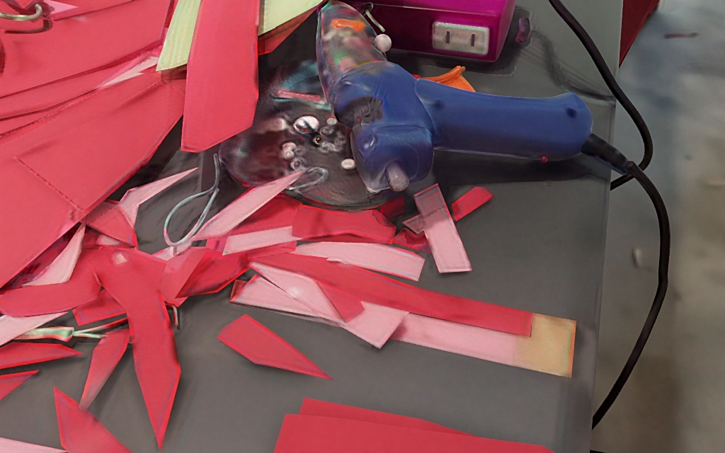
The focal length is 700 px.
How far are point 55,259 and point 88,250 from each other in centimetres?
1.3

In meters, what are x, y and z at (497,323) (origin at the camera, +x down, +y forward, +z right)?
(0.035, 0.248, 0.048)

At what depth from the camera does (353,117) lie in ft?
0.94

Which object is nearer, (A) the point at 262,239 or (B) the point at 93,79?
(A) the point at 262,239

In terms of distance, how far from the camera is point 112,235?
0.28 m

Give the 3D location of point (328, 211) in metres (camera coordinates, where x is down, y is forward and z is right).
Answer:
(-0.006, 0.287, -0.014)

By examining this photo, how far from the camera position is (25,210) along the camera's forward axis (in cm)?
28.6

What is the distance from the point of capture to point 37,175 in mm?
301

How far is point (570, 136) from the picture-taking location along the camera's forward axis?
0.29m

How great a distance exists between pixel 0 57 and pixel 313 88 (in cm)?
16.8

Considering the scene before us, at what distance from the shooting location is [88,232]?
0.939 ft

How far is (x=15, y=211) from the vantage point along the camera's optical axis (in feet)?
0.94

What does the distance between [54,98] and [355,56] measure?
0.15 meters

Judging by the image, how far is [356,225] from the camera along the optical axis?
28.1 centimetres

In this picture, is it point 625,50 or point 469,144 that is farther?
point 625,50

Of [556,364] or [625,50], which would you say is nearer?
[556,364]

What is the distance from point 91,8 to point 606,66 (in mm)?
289
